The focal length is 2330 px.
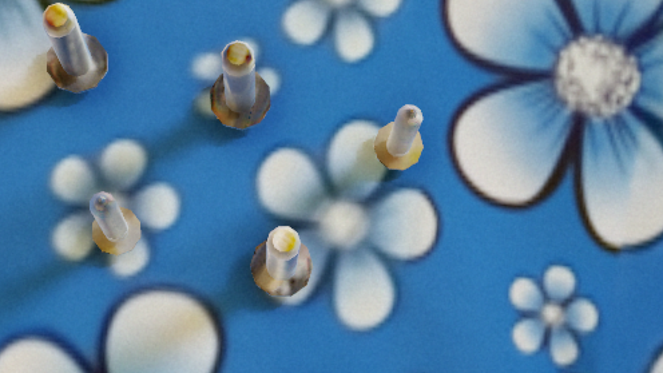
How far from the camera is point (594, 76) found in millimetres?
435

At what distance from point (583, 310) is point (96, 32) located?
0.341ft

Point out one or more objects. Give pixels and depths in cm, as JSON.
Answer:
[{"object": "thick metal bolt", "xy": [66, 64], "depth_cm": 41.7}]

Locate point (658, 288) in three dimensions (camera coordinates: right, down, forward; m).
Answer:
(0.060, 0.019, 0.430)

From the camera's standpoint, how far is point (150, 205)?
1.407ft

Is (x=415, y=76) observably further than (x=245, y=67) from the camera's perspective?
Yes

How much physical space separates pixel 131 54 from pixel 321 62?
35mm

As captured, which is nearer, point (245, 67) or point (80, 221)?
point (245, 67)

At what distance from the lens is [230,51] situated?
0.385m

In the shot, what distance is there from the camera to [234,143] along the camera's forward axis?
0.431 meters

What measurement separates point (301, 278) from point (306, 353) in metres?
0.014

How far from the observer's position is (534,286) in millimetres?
429

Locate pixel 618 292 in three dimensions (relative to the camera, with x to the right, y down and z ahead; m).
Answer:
(0.053, 0.019, 0.429)

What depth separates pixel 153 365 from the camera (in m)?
0.425

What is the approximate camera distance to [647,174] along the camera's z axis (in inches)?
17.03

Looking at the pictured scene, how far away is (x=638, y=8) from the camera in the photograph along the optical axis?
0.437 m
